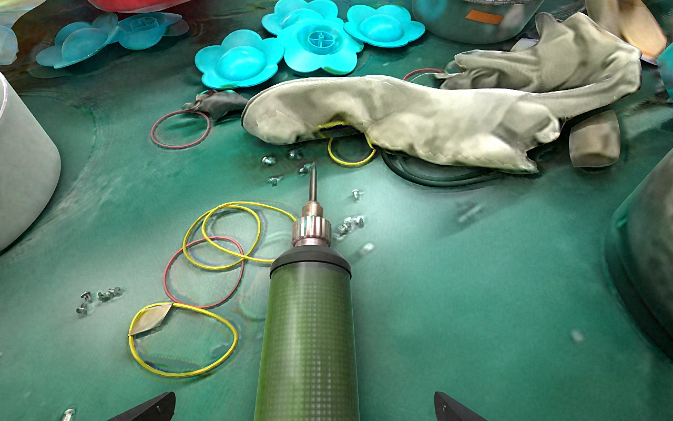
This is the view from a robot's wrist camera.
Which is the more distant of the light blue plastic flower near (261, 60) and the beige rags near (574, 72)?
Answer:
the light blue plastic flower
For this image, determine the depth of the green electric screwdriver near (322, 350).
Answer:
12.9cm
Is the beige block near (596, 145) in excess of 9cm from the lens? (yes/no)
Answer:
yes
Estimate depth: the turquoise flower near (76, 39).
Answer:
28.9cm
Estimate how far the beige rags near (574, 72) lies from pixel (492, 144) in the physical scene.
Answer:
9.4cm
Tell me which of pixel (173, 8) and pixel (492, 144) is more distant from the lens.
Answer:
pixel (173, 8)
